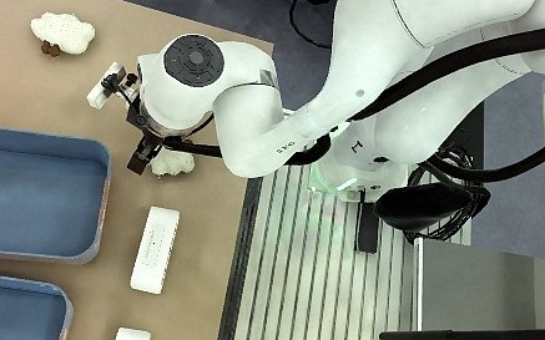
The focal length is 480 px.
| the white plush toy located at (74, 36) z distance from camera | 35.9 inches |
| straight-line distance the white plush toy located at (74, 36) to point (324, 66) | 54.4 inches |
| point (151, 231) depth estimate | 30.8 inches |
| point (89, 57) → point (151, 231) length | 15.3 inches |
